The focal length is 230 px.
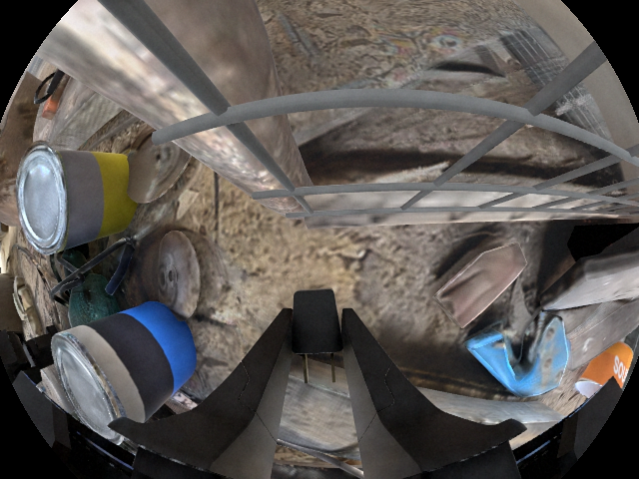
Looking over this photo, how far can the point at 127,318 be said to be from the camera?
0.456 ft

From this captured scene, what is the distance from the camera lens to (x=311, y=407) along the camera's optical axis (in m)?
0.136

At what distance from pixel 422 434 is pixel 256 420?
0.132 feet

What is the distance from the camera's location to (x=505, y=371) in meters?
0.153

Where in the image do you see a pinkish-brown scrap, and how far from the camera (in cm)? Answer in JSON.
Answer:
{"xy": [495, 270], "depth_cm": 16.0}

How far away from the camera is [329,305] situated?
8.9 centimetres

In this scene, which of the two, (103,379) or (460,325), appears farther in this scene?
(460,325)

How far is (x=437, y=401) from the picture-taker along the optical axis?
0.152 meters

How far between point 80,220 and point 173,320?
12.7cm

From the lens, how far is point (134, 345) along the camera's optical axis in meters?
0.121

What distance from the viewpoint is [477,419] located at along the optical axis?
12.2 cm

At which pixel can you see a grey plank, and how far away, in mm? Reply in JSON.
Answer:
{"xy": [579, 283], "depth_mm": 98}

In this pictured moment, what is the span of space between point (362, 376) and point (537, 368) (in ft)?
0.823

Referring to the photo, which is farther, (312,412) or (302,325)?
(312,412)

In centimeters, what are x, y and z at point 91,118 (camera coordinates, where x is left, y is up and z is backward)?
(26.1, 13.9, -15.0)

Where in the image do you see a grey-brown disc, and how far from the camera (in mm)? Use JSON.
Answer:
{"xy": [174, 263], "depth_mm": 186}

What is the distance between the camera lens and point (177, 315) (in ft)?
0.607

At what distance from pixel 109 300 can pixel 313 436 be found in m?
0.252

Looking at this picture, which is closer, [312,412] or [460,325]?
[312,412]

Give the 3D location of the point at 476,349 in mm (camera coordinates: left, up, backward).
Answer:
(-145, -102, -165)
